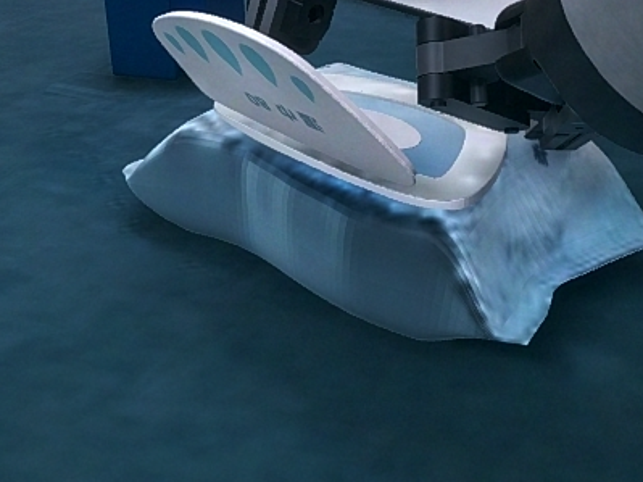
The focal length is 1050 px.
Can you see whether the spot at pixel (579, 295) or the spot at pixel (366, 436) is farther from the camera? spot at pixel (579, 295)
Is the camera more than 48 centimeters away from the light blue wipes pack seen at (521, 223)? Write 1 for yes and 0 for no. 0
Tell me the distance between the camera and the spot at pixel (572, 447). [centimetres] 32.2
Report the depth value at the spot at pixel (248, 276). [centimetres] 40.5
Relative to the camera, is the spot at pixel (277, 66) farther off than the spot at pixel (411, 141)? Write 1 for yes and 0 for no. 0
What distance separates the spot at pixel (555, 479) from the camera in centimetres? 31.1
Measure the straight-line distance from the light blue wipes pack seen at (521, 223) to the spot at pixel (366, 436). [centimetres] 9.8
